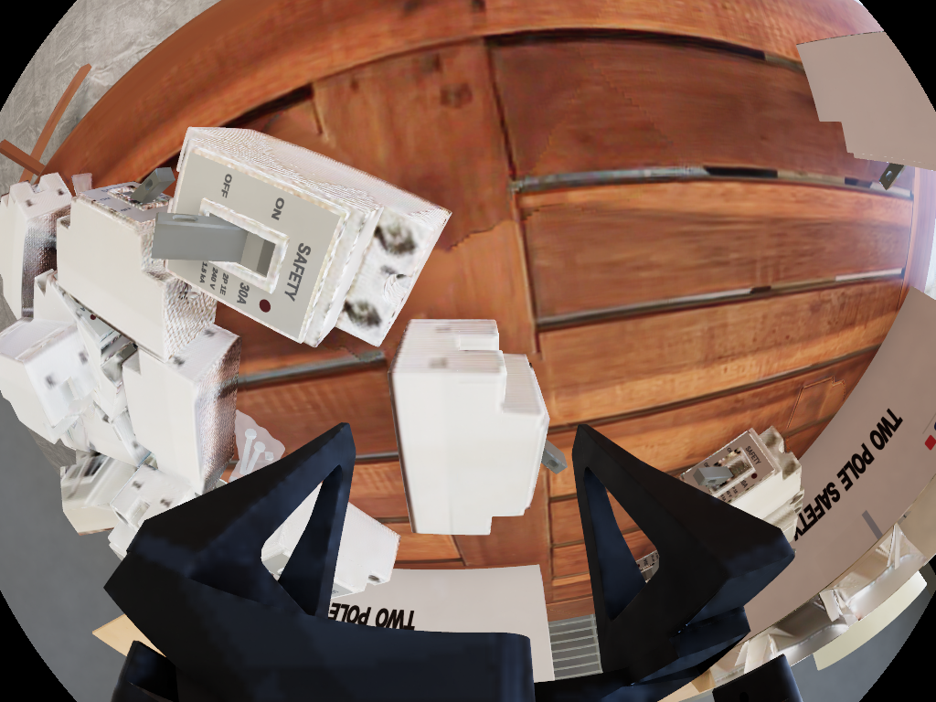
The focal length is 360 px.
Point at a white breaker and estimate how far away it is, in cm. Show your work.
Pixel: (446, 462)
Opposite edges: (395, 435), (547, 411)
Size in the image = √((547 − 395)² + (435 − 411)²) = 154 px
Real size ≈ 4.7 cm
Distance from the camera = focal length × real size / size in the image = 360 × 4.7 / 154 = 11.0 cm
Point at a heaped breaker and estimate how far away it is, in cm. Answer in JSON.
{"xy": [179, 402], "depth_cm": 10.8}
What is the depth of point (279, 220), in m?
0.066
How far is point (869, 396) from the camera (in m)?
0.130
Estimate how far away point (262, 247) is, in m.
0.068
